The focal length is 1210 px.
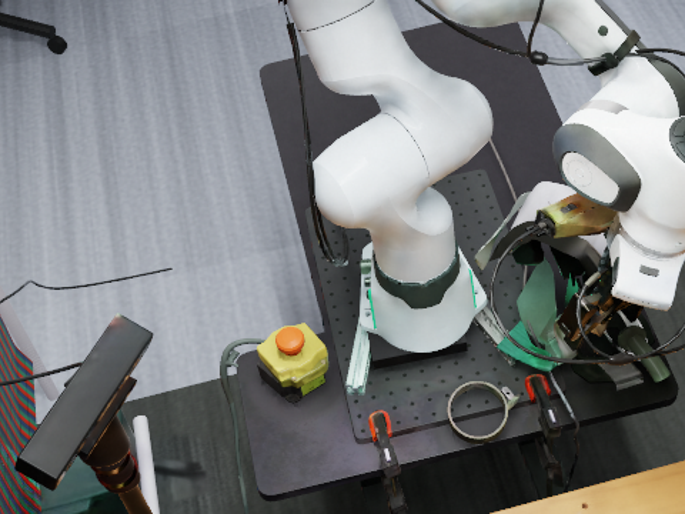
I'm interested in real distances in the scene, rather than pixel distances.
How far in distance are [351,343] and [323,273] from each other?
146 millimetres

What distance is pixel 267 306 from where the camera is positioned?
2.966m

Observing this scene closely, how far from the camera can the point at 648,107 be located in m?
1.268

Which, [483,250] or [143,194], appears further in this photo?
[143,194]

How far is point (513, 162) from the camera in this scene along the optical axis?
2.002 meters

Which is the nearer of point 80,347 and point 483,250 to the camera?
point 483,250

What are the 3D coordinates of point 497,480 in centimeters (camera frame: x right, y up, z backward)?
(32.9, -47.5, -257.3)

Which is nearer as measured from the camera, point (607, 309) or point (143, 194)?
point (607, 309)

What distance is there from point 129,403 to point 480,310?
131.3 centimetres

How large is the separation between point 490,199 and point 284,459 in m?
0.549

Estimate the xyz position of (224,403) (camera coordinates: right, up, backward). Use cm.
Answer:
(-27.0, -33.6, -279.6)

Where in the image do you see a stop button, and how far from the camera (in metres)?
[296,356], 1.720 metres

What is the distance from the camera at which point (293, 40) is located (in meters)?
1.417

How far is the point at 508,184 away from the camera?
196.2 cm

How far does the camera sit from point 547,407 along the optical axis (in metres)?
1.636

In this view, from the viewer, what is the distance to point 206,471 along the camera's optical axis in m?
2.683

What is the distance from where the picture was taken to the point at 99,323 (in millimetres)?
3000

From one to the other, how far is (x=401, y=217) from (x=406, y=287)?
0.524 feet
